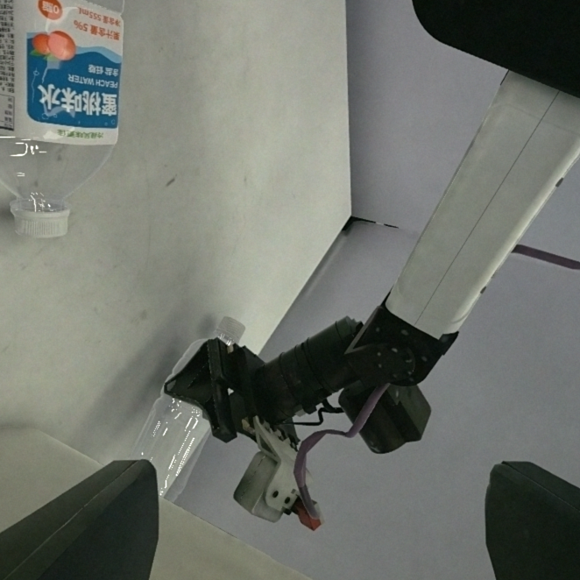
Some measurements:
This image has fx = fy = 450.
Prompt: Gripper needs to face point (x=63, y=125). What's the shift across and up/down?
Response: 4.8 in to the left / 5.0 in up.

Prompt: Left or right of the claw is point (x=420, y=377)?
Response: Right.

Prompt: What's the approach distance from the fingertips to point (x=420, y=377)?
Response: About 11.2 in.

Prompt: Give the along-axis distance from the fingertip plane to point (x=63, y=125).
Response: About 6.2 in.

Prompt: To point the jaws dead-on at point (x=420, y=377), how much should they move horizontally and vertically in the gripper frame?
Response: 3.8 in to the right / 0.8 in down.

